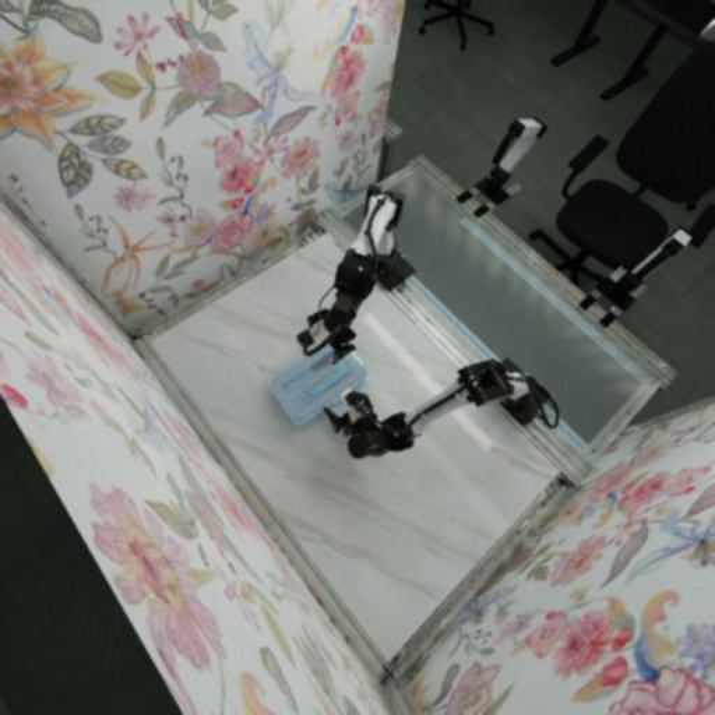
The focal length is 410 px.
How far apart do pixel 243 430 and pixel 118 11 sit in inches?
37.21

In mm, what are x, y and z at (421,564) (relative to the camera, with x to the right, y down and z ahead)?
(168, 549, 1094)

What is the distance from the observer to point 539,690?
2.034 feet

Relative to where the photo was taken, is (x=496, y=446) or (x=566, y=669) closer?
(x=566, y=669)

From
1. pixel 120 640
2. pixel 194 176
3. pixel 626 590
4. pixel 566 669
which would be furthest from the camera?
pixel 120 640

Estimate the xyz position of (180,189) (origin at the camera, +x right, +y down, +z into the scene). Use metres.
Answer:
(-0.451, -0.430, 1.056)

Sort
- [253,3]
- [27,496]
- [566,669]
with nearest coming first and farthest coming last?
1. [566,669]
2. [253,3]
3. [27,496]

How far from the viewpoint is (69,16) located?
2.198ft

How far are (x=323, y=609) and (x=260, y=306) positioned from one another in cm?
89.9

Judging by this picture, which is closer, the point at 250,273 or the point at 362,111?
the point at 362,111

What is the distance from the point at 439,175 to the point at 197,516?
158.9 cm

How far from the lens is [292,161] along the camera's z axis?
4.090 feet

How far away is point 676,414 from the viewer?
1.138 meters

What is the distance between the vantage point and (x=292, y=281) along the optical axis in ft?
4.648

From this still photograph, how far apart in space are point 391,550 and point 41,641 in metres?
1.486

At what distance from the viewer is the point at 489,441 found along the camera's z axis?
1245 millimetres

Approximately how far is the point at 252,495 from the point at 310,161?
1.019 metres

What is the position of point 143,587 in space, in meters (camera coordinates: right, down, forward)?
(-0.135, 0.144, 0.260)

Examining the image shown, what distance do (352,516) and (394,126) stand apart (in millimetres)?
1574

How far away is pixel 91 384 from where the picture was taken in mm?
480

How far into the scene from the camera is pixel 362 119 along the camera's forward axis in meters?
1.316

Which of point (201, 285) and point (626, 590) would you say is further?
point (201, 285)

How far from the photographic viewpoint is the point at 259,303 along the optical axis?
53.97 inches
